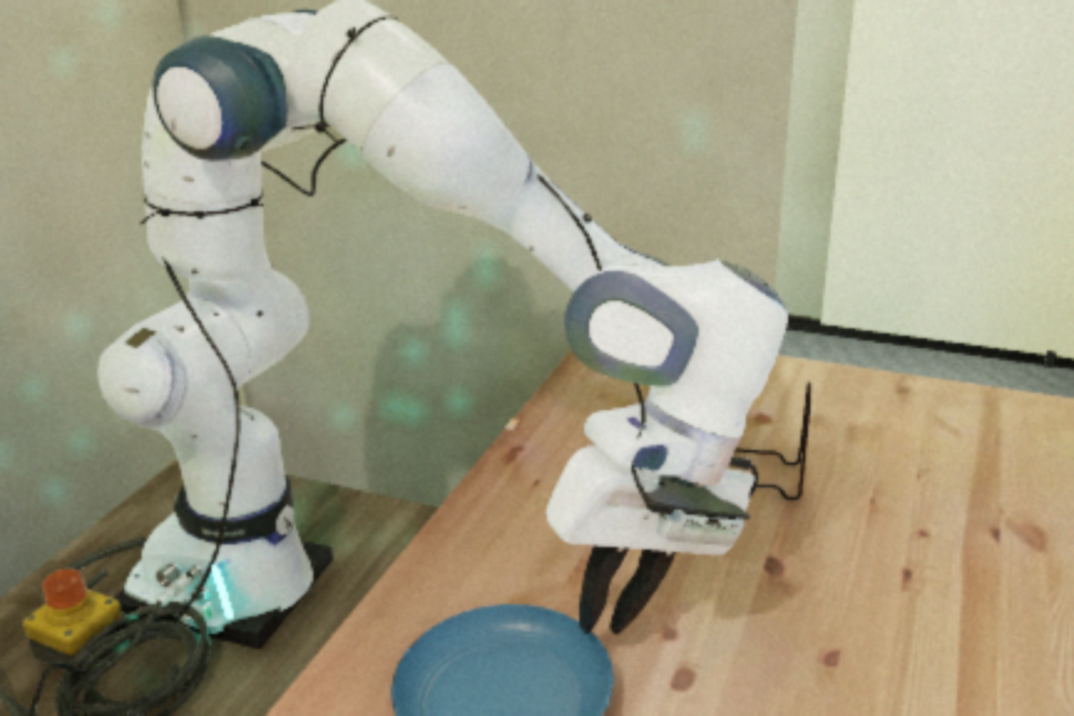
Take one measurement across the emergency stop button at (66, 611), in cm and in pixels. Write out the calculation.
Real size: about 8.7 cm
Opposite edges: (30, 644), (91, 591)
Apparent size = sqrt((91 - 30)^2 + (644 - 591)^2) = 81 px
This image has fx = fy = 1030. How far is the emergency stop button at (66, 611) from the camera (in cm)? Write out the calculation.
Depth = focal length * real size / apparent size = 1030 * 8.7 / 81 = 110.6 cm
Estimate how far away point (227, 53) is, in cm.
84.7
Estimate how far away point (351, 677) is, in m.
0.948
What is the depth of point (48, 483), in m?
1.494
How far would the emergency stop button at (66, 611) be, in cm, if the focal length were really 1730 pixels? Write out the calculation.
Depth = focal length * real size / apparent size = 1730 * 8.7 / 81 = 185.8 cm
